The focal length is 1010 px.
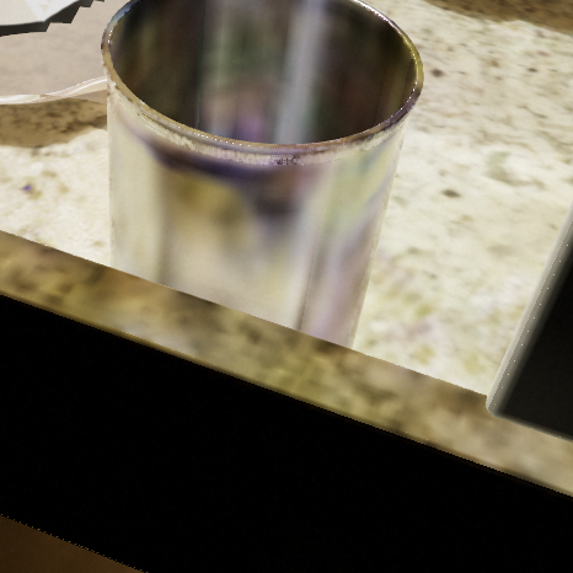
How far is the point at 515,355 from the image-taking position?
205 millimetres

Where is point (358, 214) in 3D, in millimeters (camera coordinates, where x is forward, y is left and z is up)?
(268, -19, 19)

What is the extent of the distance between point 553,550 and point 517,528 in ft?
0.03

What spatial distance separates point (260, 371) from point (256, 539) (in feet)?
0.21

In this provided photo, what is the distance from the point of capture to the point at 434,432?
0.763 ft

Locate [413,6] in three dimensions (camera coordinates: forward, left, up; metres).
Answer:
(0.589, -0.074, 0.163)

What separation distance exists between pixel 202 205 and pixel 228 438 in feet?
0.19

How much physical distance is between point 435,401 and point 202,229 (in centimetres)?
7.3

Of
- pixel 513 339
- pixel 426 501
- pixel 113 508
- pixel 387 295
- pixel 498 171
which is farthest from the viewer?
pixel 498 171

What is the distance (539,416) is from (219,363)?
0.244 ft

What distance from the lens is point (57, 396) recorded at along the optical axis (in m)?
0.27

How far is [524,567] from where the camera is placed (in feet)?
0.81

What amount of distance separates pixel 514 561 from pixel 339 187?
0.10 meters

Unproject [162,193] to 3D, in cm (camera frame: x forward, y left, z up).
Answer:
(25.8, 3.2, 2.4)

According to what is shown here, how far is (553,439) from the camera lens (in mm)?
235

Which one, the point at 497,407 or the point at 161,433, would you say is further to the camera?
the point at 161,433

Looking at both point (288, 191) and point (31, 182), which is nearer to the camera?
point (288, 191)

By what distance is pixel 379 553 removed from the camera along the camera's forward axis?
0.26m

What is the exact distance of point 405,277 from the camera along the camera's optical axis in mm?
421

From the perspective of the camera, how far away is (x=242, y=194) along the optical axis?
0.25 meters

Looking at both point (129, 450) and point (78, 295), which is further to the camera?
point (129, 450)

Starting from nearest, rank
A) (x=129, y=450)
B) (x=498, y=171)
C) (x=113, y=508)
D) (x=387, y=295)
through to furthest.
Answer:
(x=129, y=450), (x=113, y=508), (x=387, y=295), (x=498, y=171)

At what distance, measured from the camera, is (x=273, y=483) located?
0.850 ft
